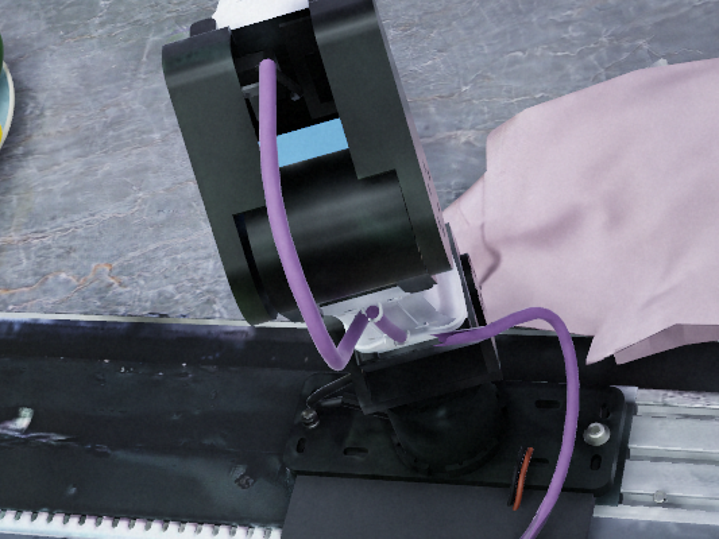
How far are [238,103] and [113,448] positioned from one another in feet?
1.58

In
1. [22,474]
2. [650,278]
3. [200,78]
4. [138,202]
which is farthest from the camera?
[138,202]

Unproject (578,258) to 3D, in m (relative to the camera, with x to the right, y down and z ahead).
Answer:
(0.132, -0.007, 1.224)

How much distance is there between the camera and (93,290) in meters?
1.35

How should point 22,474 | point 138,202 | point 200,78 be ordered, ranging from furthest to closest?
point 138,202, point 22,474, point 200,78

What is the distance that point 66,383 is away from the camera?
1.31m

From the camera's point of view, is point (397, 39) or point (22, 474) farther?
point (397, 39)

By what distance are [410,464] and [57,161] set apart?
402 millimetres

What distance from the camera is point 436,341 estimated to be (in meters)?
1.08

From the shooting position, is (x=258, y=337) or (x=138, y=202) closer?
(x=258, y=337)

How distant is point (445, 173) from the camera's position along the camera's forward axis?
1335 millimetres

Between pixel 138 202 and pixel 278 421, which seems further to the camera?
pixel 138 202

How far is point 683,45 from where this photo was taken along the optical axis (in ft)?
4.43

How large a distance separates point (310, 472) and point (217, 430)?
0.267 ft

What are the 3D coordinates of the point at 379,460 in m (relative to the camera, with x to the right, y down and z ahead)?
(0.012, 0.112, 1.192)

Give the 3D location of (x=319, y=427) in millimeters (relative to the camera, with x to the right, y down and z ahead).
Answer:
(-24, 95, 1217)

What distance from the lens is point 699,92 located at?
123.8 cm

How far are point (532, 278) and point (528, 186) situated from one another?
2.55 inches

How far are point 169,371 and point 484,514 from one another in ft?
0.81

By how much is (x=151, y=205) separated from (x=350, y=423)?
10.13 inches

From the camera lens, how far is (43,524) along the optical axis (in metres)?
1.24

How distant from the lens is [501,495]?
116.3cm

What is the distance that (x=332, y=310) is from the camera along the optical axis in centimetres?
91.4
